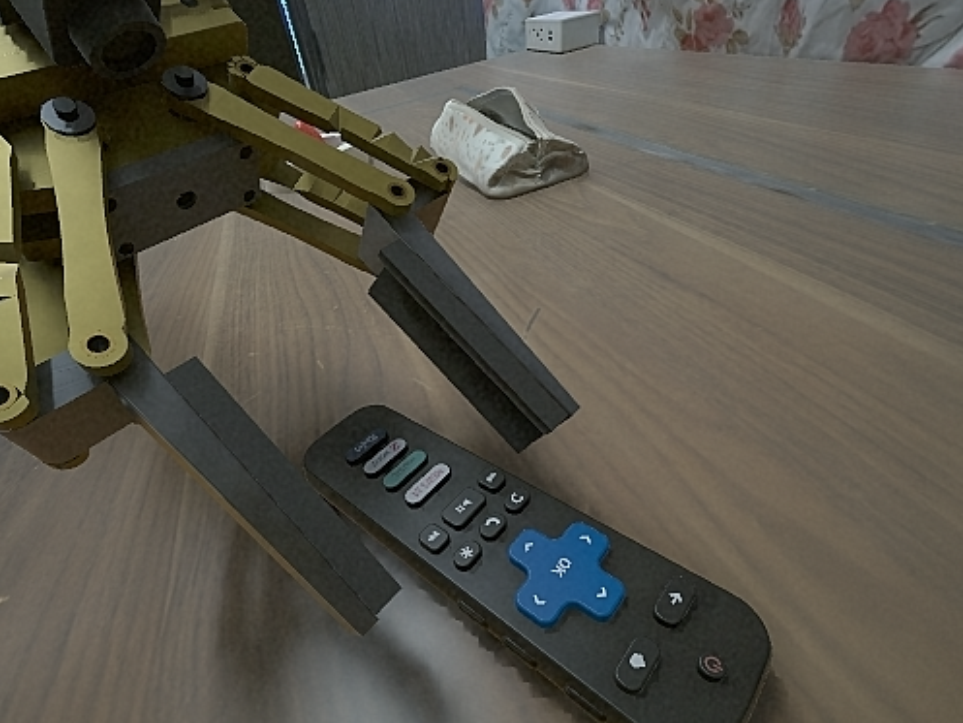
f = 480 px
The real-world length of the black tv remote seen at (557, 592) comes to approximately fourteen centimetres.
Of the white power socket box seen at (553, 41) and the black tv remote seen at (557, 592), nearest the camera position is the black tv remote.
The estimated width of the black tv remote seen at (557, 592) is four centimetres.
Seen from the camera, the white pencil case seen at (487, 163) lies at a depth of thirty-six centimetres.
